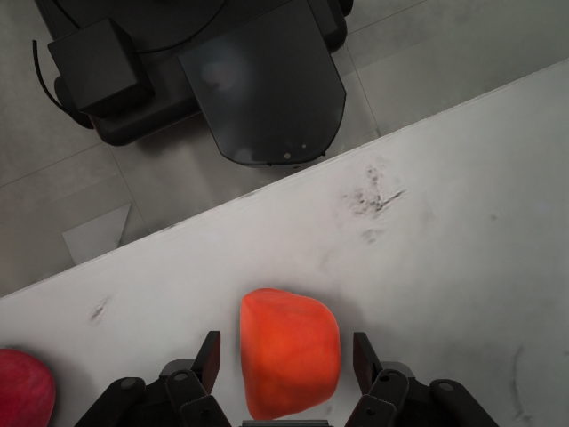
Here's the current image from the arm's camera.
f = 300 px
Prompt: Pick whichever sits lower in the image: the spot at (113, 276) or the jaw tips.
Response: The jaw tips

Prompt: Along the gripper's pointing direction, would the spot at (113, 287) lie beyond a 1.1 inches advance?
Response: No

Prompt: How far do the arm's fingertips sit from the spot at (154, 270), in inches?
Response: 3.6 inches

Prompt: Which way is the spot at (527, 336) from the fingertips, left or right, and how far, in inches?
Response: 6.1 inches to the right

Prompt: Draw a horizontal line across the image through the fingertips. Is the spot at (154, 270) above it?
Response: Yes

